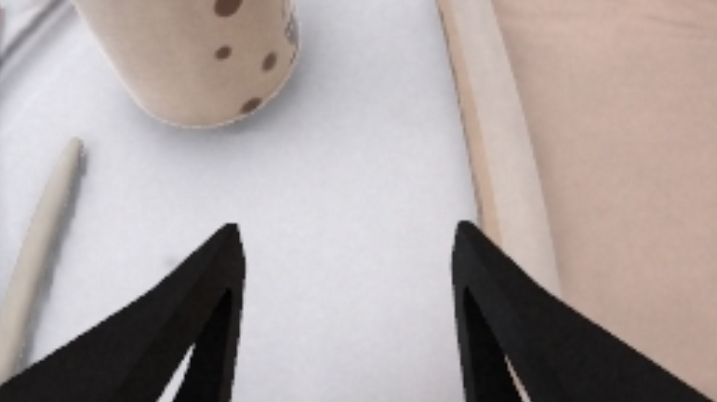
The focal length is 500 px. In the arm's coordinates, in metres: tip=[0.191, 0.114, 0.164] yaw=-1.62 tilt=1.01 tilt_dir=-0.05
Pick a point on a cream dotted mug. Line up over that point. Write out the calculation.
Cream dotted mug: pixel (224, 6)
Going straight down, the gripper lands at: (352, 291)
Gap right in the image ~ -0.041 m
Gap up in the image ~ 0.082 m
Image right, in the arm's axes = (cos(yaw), sin(yaw)) = (cos(-1.62), sin(-1.62)) = (-0.049, -0.999)
Image up, in the arm's axes = (-sin(yaw), cos(yaw)) = (0.999, -0.049)
Move = gap right * image right + gap up * image up = -0.041 * (-0.049, -0.999) + 0.082 * (0.999, -0.049) = (0.084, 0.037) m
Target = tip + move = (0.191, 0.114) + (0.084, 0.037) = (0.275, 0.151) m
Distance to move = sqrt(0.084**2 + 0.037**2) = 0.092 m
Lined up to begin with (within 0.02 m)? 0.092 >= 0.02, so no
